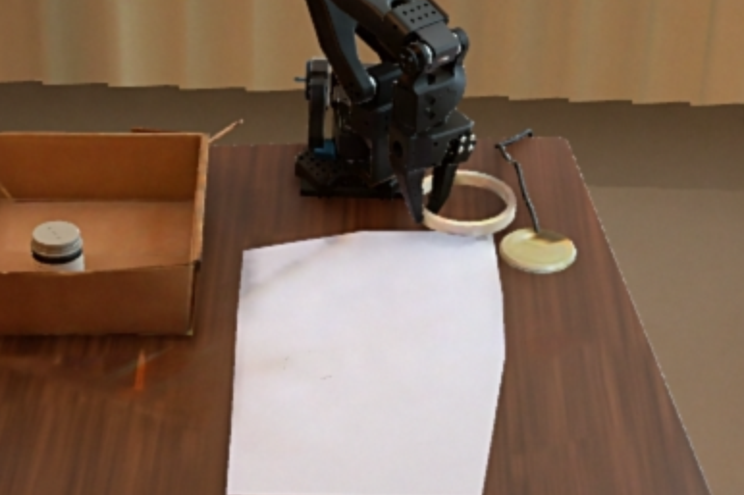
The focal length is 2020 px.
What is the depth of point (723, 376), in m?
2.91
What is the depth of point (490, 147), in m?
1.91
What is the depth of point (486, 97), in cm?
362.0
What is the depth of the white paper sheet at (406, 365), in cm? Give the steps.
Actual span: about 21.0 cm
Opposite edges: (235, 362), (502, 367)
Span in the image = sqrt((502 - 235)^2 + (367 - 362)^2) = 267 px
Distance = focal length * actual span / span in the image = 2020 * 21.0 / 267 = 158.9 cm
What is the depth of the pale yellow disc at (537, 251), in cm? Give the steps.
Actual span: about 6.6 cm
Opposite edges: (499, 251), (575, 251)
Span in the image = 575 - 499 = 76 px
Distance = focal length * actual span / span in the image = 2020 * 6.6 / 76 = 175.4 cm
